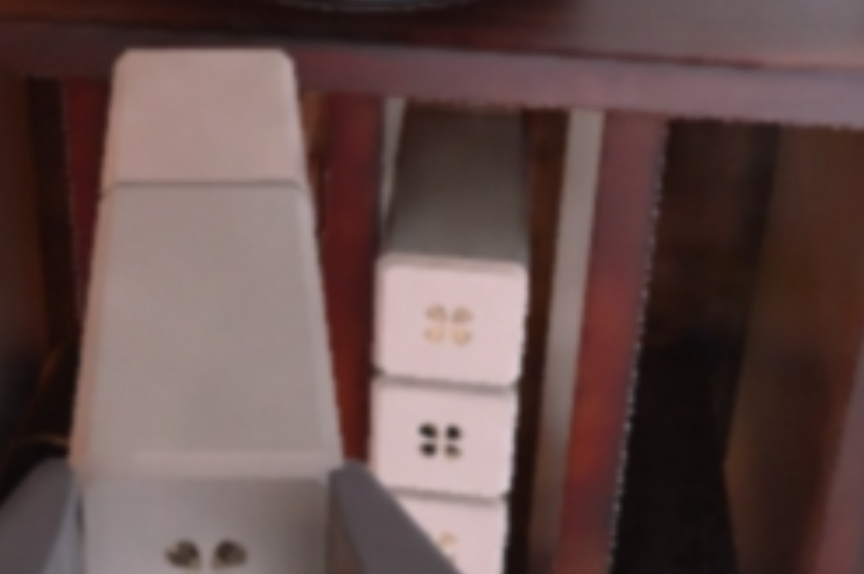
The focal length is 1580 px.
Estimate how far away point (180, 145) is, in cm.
16.8
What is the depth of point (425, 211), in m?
0.236
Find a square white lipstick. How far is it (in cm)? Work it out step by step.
Position in the image: (204, 96)
Opposite edges: (109, 124), (299, 124)
Size in pixels = 299 - 109 = 190 px
True size ≈ 2.1 cm
Depth = focal length * true size / size in pixels = 1580 * 2.1 / 190 = 17.5 cm
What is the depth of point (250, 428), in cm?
12.4
